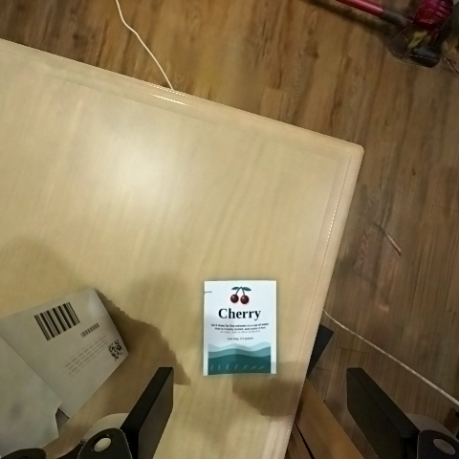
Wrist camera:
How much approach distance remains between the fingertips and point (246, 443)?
8.0 cm
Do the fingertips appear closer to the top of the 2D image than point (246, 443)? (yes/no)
Yes
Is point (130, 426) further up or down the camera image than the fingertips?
Down
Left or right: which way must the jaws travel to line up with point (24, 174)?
Left
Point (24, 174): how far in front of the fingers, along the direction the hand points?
6.9 cm
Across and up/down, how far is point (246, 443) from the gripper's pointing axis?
0.5 cm to the left, 11.1 cm down
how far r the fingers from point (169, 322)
10.6 cm
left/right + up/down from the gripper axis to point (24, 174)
20.8 cm to the left, 13.3 cm up
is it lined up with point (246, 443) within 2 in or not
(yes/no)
No
